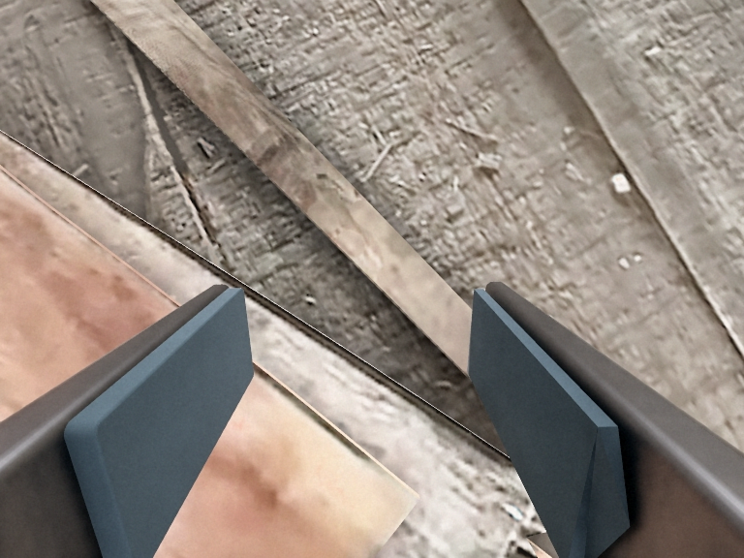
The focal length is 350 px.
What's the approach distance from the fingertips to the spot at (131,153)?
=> 4.4 inches
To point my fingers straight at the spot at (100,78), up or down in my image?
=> up
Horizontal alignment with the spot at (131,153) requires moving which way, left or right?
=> left
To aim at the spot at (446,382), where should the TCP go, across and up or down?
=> right: 1.5 inches and down: 2.3 inches
